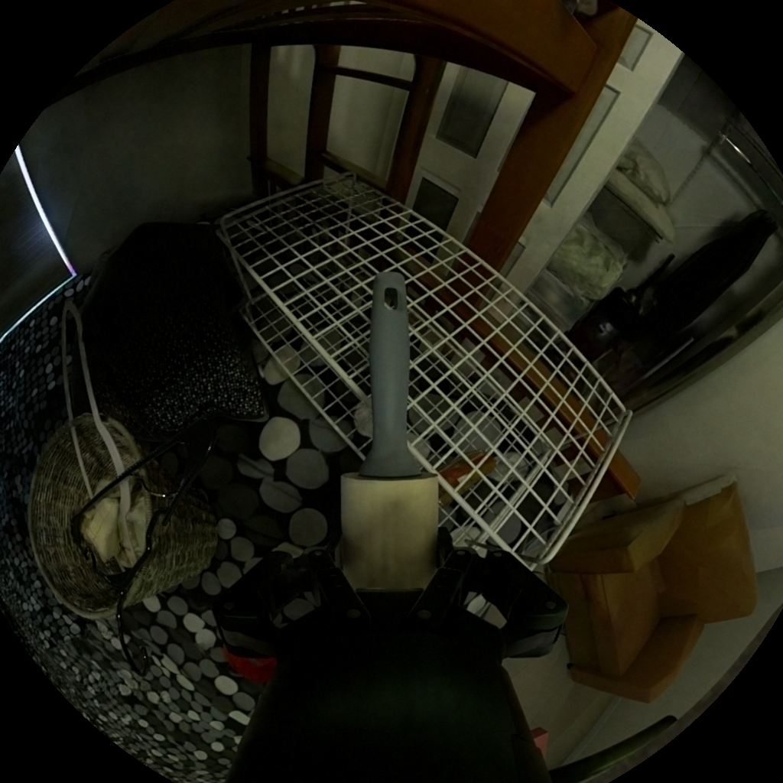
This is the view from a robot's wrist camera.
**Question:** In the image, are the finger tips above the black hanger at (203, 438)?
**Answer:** No.

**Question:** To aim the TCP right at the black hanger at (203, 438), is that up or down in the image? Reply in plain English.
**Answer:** In the wrist camera frame, the gripper points at the black hanger at (203, 438) by going up.

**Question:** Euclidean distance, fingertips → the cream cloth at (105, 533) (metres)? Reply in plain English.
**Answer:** The straight-line distance between the gripper tips and the cream cloth at (105, 533) is 0.394 metres.

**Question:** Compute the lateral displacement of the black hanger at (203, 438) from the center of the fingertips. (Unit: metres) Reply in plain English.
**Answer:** Compared with the fingertips, the black hanger at (203, 438) sits off to the side by 0.160 metres left.

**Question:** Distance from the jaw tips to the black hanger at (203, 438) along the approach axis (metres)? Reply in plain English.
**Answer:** Only counting the approach direction, the black hanger at (203, 438) is forward of the fingertip plane by 0.039 metres.

